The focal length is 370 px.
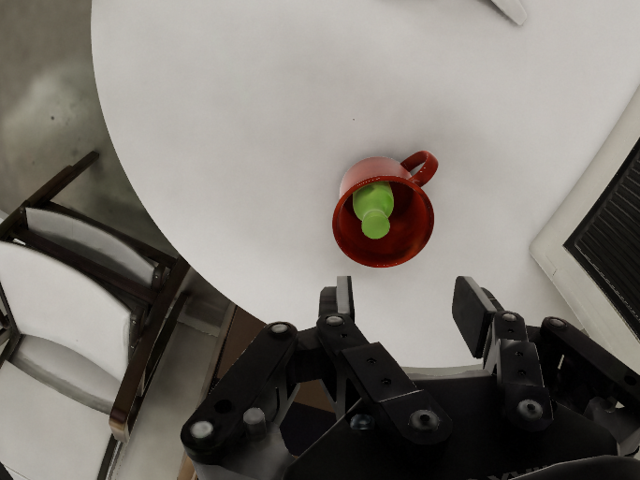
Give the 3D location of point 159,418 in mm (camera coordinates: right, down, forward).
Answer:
(-525, 579, 1027)

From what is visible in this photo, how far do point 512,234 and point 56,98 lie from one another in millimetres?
1412

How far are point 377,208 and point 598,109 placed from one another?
30.7 centimetres

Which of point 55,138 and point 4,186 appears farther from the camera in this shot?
point 4,186

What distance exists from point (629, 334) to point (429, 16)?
34.7 centimetres

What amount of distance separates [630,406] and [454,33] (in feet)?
1.11

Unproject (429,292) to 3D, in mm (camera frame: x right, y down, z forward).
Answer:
(141, 68, 460)

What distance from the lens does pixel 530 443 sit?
6.4cm

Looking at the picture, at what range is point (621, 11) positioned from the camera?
0.26m

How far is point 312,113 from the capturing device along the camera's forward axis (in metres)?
0.35

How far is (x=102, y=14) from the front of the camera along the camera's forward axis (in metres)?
0.29

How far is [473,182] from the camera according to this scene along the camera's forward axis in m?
0.38

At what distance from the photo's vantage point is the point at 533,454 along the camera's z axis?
0.06m

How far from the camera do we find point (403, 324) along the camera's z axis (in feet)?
1.61

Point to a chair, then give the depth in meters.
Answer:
(75, 432), 0.797 meters

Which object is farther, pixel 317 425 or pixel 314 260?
pixel 317 425

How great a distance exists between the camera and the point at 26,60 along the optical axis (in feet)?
3.05

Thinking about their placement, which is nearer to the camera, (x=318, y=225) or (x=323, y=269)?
(x=318, y=225)
